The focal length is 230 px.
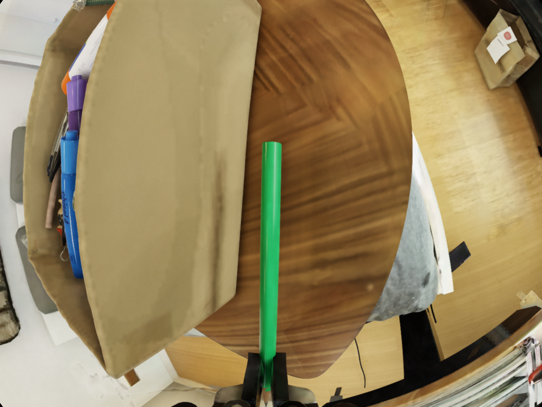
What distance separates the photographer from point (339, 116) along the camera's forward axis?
12.5cm

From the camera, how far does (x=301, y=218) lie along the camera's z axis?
13.9 centimetres

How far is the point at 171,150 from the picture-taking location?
0.09 meters

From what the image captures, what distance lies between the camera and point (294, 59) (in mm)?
132

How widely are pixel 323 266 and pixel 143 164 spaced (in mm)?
112

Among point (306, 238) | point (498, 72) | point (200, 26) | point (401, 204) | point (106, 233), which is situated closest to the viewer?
point (106, 233)

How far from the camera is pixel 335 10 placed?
0.12 m

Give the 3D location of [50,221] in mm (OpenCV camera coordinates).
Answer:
(-222, 18, 157)

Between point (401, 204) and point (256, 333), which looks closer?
point (401, 204)

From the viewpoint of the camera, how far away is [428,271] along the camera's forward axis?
529 millimetres

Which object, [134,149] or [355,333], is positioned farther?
[355,333]

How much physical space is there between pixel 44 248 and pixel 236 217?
21.7cm

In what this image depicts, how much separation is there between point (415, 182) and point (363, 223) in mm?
539

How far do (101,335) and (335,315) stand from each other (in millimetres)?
129

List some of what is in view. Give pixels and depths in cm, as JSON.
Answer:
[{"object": "green pencil", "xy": [271, 258], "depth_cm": 10.0}, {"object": "paper bag", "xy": [486, 56], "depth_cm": 59.1}]

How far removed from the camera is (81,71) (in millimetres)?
113

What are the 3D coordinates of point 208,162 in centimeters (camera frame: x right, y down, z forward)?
(-3.1, -2.0, 11.1)

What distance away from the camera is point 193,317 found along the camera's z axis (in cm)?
11.4
